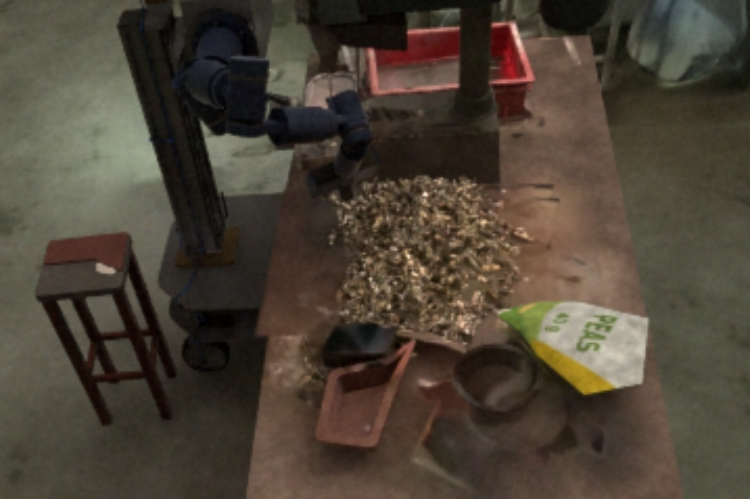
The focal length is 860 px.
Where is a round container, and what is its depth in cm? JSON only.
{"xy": [491, 376], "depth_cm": 168.6}
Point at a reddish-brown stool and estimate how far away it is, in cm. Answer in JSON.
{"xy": [103, 274], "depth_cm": 242.8}
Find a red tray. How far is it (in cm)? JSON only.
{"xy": [343, 408], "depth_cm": 168.9}
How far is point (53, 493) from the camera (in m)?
2.728
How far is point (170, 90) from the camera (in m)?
2.263
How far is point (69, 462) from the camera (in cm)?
280.1
